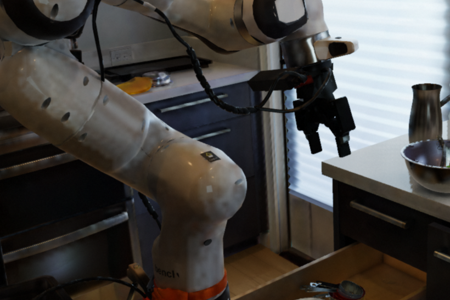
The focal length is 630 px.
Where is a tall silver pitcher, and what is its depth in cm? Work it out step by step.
Location: (419, 120)
Opposite edges: (409, 113), (441, 113)
Span in pixels = 441 − 409 = 32 px
Actual span ≈ 7.9 cm
Distance from the camera = focal length × actual span ÷ span in pixels = 630 × 7.9 ÷ 32 = 155.5 cm
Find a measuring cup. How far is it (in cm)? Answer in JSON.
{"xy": [348, 286], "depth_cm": 150.9}
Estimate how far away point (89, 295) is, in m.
2.45
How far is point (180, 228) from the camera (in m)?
0.88
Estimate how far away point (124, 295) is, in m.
2.55
